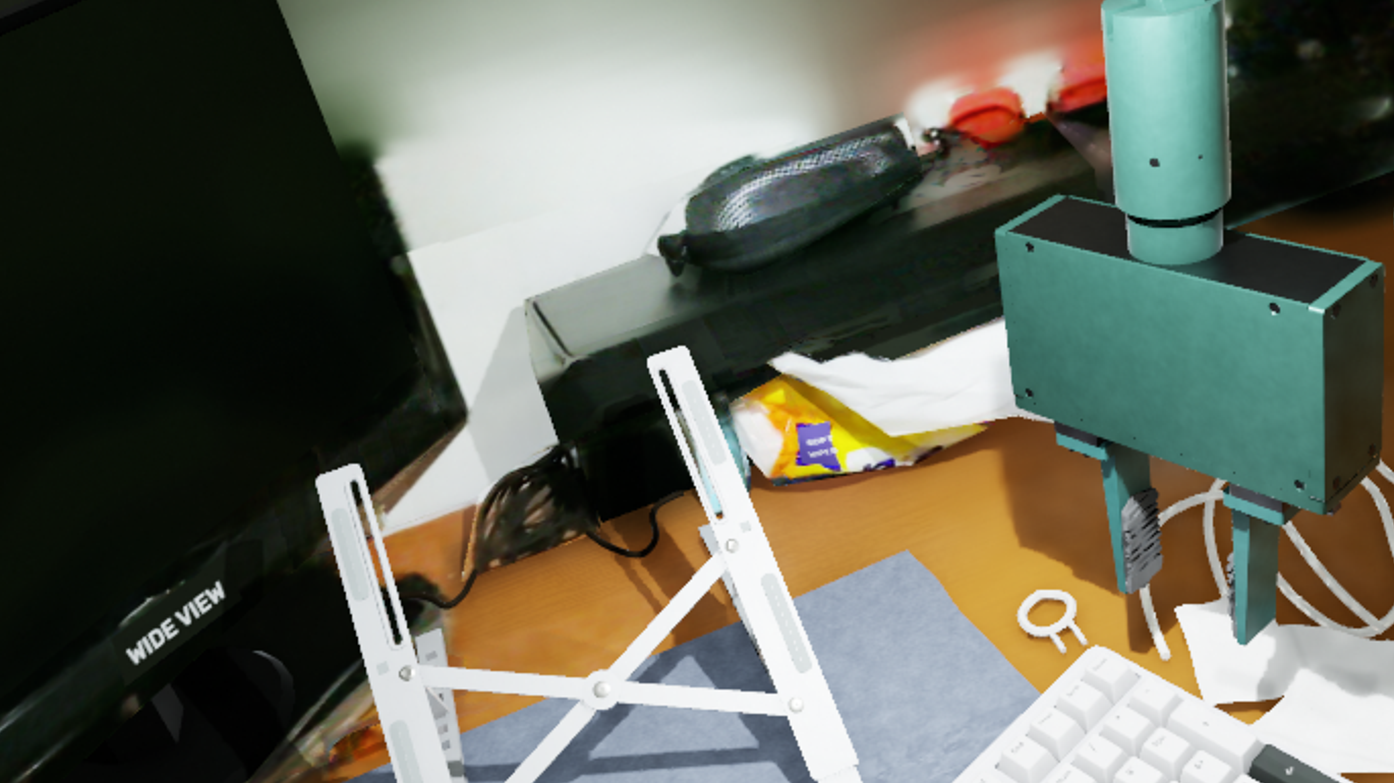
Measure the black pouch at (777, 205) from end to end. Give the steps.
Real size ≈ 16.1 cm
Edge pixels: (679, 260), (909, 132)
Apparent size = √((909 − 679)² + (260 − 132)²) = 263 px
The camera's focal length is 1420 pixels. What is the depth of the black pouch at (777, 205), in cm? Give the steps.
Depth = focal length × real size / apparent size = 1420 × 16.1 / 263 = 86.9 cm
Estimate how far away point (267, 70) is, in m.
0.77
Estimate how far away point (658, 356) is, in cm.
72.6
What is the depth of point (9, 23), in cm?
65.0
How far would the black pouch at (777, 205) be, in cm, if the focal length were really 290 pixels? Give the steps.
Depth = focal length × real size / apparent size = 290 × 16.1 / 263 = 17.8 cm
